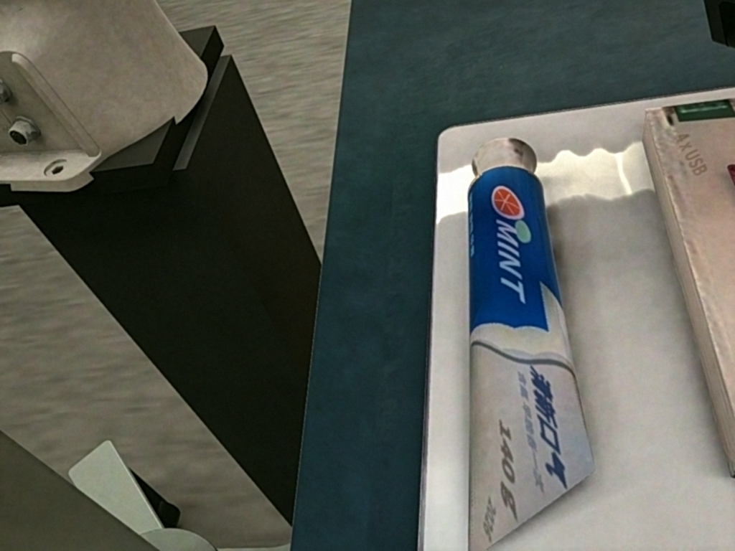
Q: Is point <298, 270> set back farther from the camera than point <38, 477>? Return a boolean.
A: True
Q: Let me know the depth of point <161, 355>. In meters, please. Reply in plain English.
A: The distance from the camera to point <161, 355> is 0.626 metres.
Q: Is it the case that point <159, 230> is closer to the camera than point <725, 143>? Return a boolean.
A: False
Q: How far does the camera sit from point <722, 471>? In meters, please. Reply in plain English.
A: As far as I can tell, point <722, 471> is 0.232 metres from the camera.
